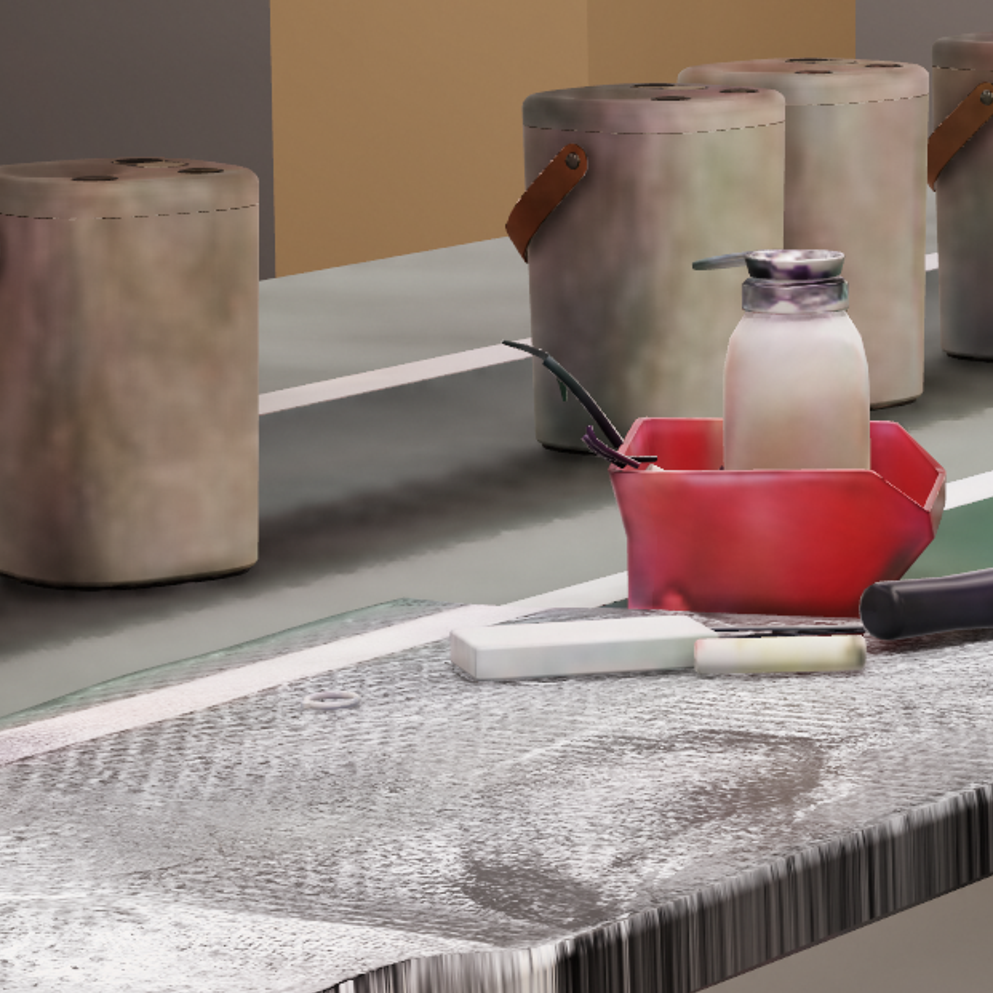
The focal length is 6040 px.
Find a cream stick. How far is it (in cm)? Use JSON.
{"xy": [851, 654], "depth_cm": 218.7}
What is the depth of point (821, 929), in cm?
190.3
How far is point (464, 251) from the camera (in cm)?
367.1
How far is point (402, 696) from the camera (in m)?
2.159
